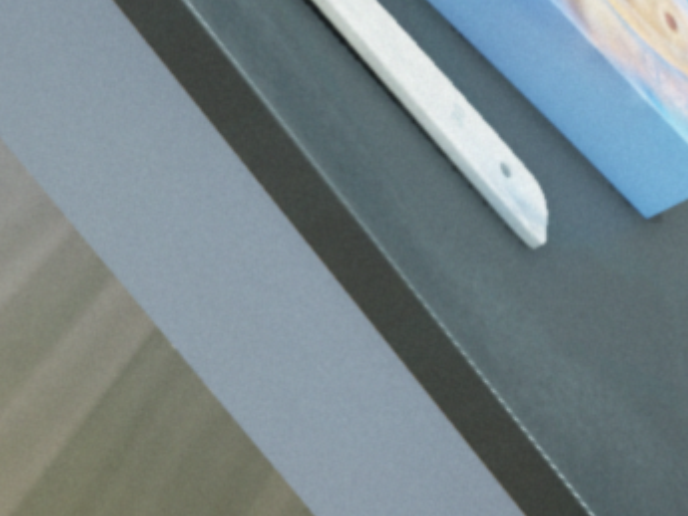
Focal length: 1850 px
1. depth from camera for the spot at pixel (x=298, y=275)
23.9 inches.
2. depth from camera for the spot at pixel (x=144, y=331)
62.9 inches.
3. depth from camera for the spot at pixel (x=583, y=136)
26.6 inches.
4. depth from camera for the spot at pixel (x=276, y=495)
64.5 inches.
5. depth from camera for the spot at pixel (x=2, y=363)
57.6 inches.
